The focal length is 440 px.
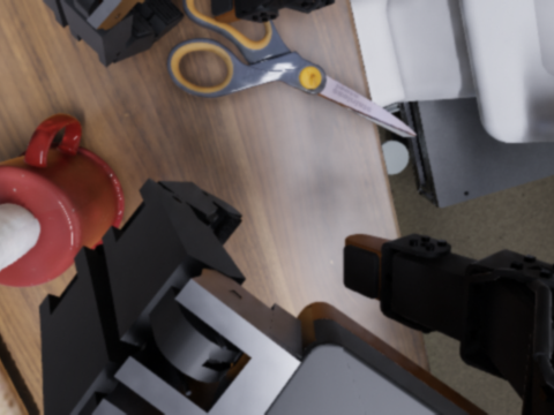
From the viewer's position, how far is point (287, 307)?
15.66 inches

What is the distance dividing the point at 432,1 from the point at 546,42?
21.1 cm

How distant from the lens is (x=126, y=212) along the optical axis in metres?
0.371

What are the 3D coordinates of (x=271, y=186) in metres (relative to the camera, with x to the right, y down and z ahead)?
(-0.004, -0.018, 0.367)

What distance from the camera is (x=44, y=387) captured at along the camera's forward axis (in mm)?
119

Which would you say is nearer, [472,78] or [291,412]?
[291,412]

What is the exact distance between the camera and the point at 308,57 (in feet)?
1.116

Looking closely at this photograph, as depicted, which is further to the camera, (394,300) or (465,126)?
(465,126)

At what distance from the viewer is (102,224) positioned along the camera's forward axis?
1.092 feet

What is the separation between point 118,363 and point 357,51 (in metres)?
0.301

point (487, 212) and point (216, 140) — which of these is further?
point (487, 212)

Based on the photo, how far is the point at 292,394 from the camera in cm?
9.0

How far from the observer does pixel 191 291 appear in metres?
0.089

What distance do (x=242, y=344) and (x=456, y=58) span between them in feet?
2.138

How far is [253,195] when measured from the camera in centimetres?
36.9

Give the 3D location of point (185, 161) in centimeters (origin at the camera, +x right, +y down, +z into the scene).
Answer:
(-7.3, -3.7, 36.0)

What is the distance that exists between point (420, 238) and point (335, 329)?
0.108m
